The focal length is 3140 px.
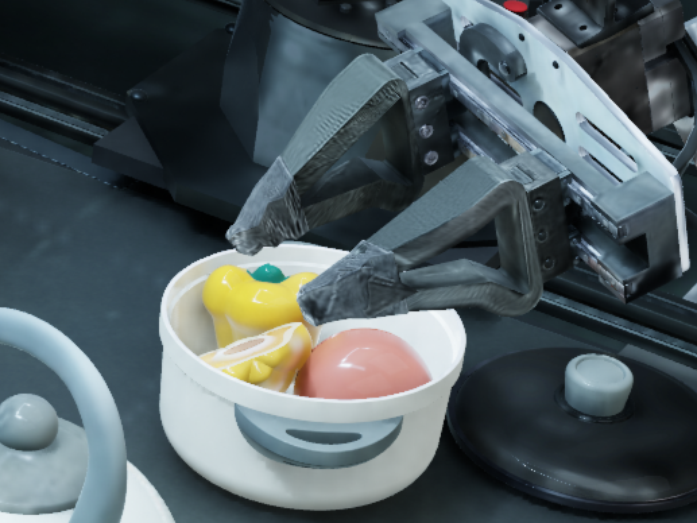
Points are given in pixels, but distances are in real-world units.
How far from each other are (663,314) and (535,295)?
1.018ft

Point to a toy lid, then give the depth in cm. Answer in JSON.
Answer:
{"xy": [585, 458], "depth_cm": 122.4}

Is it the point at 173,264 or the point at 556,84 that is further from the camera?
the point at 173,264

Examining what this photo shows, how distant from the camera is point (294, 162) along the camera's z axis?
3.416 feet

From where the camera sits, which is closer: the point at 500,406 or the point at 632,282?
the point at 632,282

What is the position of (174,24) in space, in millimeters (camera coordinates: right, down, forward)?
(-86, -117, 1558)

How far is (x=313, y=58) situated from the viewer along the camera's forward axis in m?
1.342

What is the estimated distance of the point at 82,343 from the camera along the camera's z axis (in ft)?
4.200

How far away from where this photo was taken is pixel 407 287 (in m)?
1.007

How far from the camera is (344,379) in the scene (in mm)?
1190

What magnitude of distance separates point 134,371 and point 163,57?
29.6cm

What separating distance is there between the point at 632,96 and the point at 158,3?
566 mm

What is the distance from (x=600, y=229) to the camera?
1000 mm

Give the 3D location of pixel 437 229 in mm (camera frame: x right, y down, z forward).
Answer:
(28, -10, 996)

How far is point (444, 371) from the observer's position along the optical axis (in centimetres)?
122.5

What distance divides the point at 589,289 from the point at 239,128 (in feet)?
0.576

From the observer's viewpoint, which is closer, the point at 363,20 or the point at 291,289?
the point at 291,289

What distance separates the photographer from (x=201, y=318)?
1.244 metres
